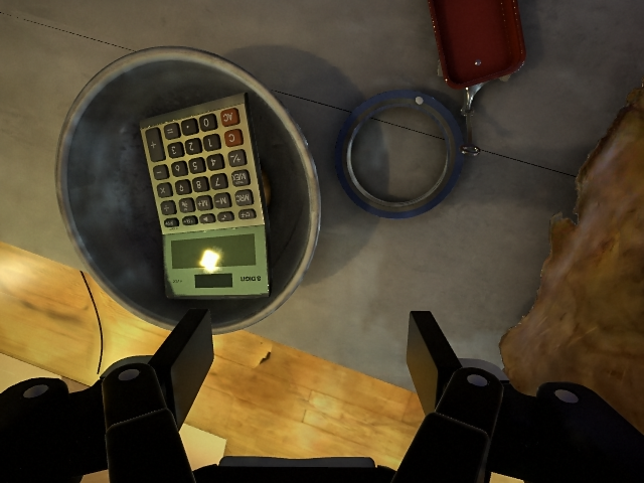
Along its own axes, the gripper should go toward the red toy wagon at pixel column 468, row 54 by 10 centimetres right and 12 centimetres up.
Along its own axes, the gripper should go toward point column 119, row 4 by 17 centimetres left and 17 centimetres up.
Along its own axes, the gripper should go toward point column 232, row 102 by 6 centimetres left and 9 centimetres up.
